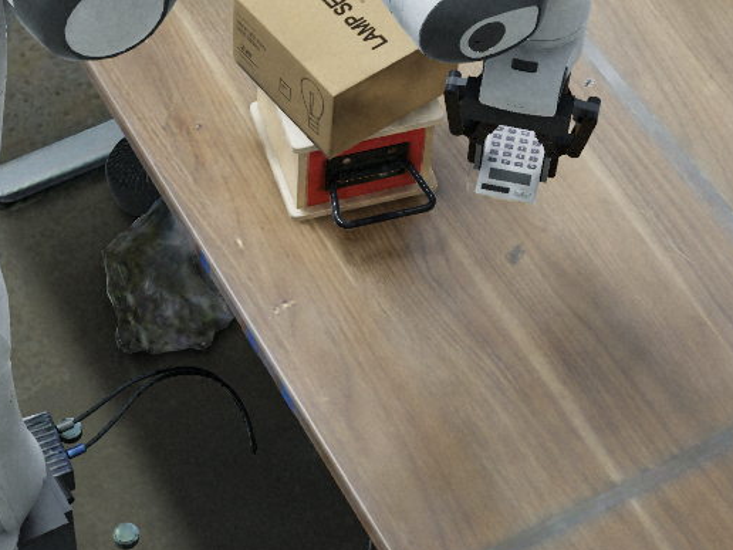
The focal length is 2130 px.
- How far is the wooden box at [290, 158] from me, looking through this camera?
- approximately 2.03 meters
- Can you tell how far the spot at [469, 317] is from the camera?
- approximately 2.00 meters
- depth of the spot at [124, 435]
- approximately 2.92 meters
- Under 4 meters from the camera, the spot at [148, 97]? (Y/N)
- Y
